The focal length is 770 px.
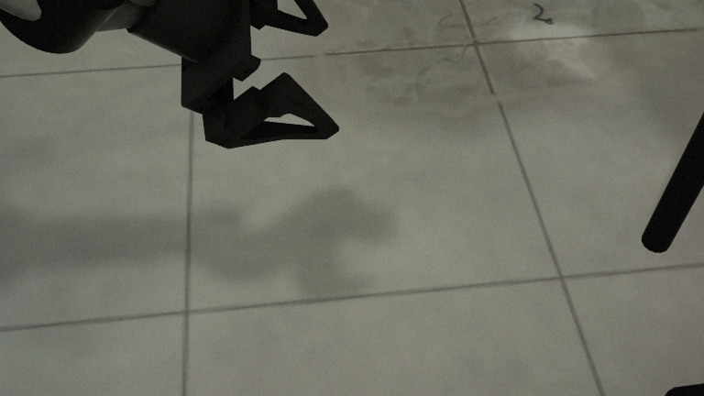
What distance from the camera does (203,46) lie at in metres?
0.468

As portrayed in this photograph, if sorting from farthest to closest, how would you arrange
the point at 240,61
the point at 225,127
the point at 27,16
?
the point at 225,127 → the point at 240,61 → the point at 27,16

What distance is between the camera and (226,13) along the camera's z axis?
0.464 metres

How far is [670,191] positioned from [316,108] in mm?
623

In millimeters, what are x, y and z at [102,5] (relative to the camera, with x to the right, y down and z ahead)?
(-128, -99, 395)

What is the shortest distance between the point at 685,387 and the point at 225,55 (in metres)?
0.661

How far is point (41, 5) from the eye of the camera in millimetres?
388

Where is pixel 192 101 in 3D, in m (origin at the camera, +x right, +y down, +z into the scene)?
(-0.099, -0.060, 0.477)

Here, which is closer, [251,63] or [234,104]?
[251,63]

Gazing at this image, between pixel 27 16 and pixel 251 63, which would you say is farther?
pixel 251 63

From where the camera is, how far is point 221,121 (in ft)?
1.581

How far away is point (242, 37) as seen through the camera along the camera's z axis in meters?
0.453

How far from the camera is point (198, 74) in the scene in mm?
480

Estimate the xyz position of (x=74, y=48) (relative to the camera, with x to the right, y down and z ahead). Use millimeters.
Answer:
(-153, -83, 424)

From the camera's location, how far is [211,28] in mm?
462

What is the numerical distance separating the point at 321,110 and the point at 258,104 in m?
0.051

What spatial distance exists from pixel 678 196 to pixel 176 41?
0.709 m

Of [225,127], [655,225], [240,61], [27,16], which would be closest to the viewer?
[27,16]

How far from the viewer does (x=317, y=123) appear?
1.669 feet

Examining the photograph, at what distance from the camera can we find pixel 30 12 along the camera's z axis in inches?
15.34

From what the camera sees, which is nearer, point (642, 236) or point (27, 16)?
point (27, 16)

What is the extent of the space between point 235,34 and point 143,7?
55mm
